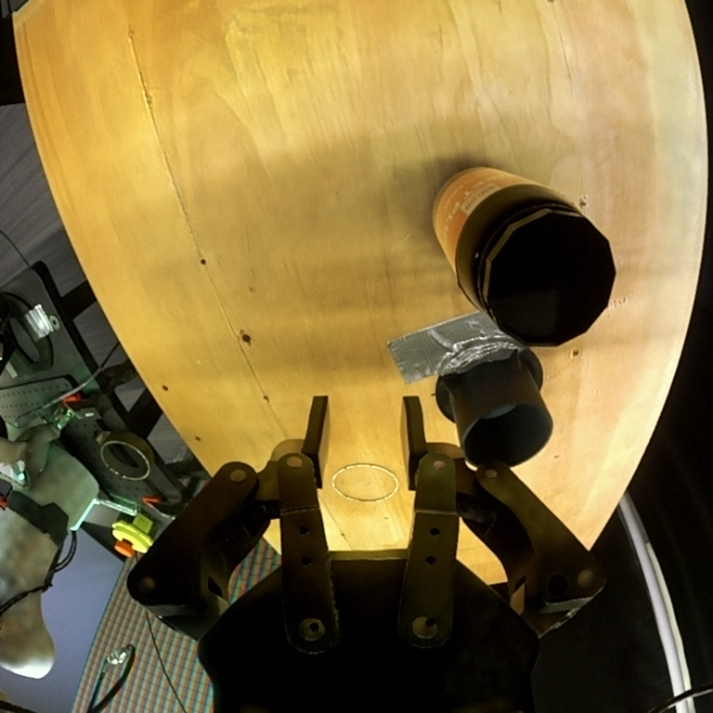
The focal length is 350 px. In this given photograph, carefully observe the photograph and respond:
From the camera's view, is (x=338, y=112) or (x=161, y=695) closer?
(x=338, y=112)

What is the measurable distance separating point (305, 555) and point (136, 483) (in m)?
0.568

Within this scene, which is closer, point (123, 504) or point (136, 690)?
point (123, 504)

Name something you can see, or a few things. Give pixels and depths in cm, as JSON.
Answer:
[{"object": "dark cylindrical container", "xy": [540, 260], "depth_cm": 12.5}, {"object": "black holder", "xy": [517, 416], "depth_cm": 31.3}]

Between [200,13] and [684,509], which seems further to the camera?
[684,509]

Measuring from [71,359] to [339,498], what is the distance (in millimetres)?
405

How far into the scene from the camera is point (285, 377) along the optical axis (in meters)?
0.326

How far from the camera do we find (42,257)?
1165 millimetres

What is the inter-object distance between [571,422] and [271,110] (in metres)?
0.405

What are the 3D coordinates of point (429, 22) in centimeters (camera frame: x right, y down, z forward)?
(4.7, -21.6, 15.3)

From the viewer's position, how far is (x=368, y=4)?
0.487 feet

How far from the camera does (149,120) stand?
196 mm

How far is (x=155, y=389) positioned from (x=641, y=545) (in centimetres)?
99.6

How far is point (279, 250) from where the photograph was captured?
10.09 inches

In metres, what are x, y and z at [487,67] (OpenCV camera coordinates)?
(0.087, -0.191, 0.167)

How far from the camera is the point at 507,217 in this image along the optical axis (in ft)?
0.409

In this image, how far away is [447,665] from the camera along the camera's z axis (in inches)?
2.26

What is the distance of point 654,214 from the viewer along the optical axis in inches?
8.01
